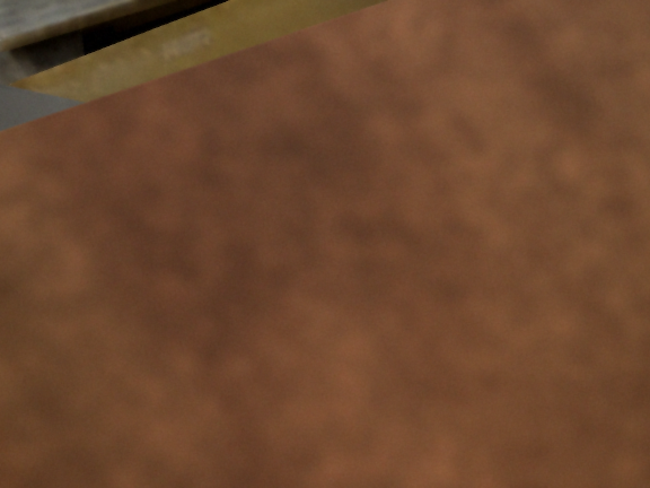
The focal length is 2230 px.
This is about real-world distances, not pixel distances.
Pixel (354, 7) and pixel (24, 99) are 19.7 centimeters apart.
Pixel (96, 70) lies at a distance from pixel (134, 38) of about 2.3 centimeters.
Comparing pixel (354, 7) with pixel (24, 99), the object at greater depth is pixel (354, 7).
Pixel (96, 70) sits 95.8 centimeters from the camera.
